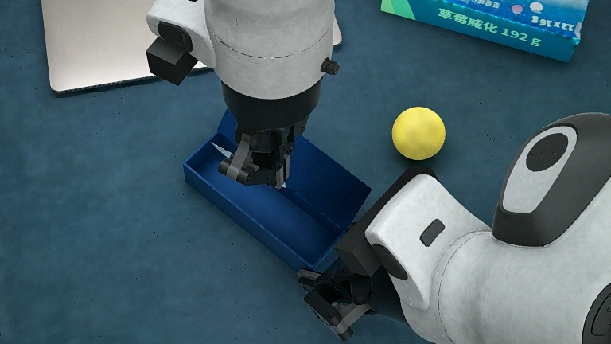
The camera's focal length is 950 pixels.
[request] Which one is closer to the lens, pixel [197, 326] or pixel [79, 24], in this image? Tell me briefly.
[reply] That's pixel [197, 326].
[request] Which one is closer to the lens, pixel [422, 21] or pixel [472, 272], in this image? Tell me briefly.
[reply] That's pixel [472, 272].
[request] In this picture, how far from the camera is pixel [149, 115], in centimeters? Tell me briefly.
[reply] The depth is 95.7 centimetres.
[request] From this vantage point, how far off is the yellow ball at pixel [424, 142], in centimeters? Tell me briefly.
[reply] Close to 89.8 centimetres.
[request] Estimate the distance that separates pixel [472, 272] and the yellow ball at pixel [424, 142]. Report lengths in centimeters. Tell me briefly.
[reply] Approximately 27.8 centimetres.
